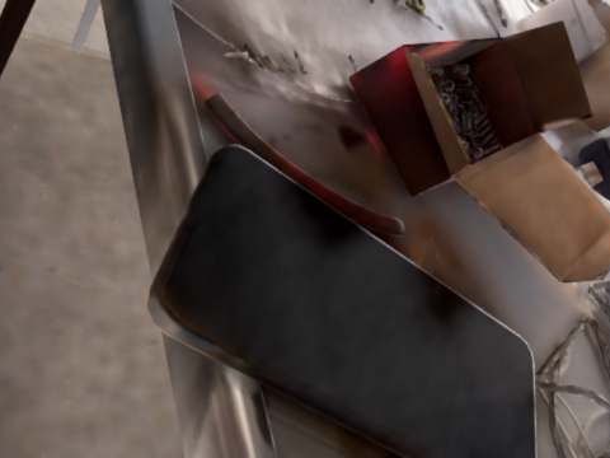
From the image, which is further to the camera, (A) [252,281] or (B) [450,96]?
(B) [450,96]

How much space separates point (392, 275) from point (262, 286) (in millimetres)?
60

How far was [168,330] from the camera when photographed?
0.178 m

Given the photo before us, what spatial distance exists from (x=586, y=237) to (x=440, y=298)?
0.260ft

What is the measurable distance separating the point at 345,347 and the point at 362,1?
19.7cm

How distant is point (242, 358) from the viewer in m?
0.184

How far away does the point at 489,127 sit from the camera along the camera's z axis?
1.086 ft

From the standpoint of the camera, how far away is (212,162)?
21.2 centimetres

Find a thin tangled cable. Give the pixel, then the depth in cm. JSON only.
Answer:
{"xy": [555, 387], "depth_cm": 26.0}

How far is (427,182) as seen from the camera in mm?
271

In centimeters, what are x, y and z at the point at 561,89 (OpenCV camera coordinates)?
(12.8, -6.9, 31.2)

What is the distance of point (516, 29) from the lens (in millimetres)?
444

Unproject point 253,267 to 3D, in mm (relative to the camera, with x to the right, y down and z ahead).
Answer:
(-16, 12, 201)

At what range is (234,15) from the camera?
25.9cm

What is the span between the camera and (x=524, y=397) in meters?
0.254

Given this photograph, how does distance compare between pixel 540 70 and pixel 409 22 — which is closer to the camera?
pixel 540 70

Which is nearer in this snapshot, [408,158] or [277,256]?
[277,256]

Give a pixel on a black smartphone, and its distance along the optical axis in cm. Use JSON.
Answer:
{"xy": [252, 298], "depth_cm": 19.5}

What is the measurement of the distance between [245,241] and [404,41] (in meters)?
0.183
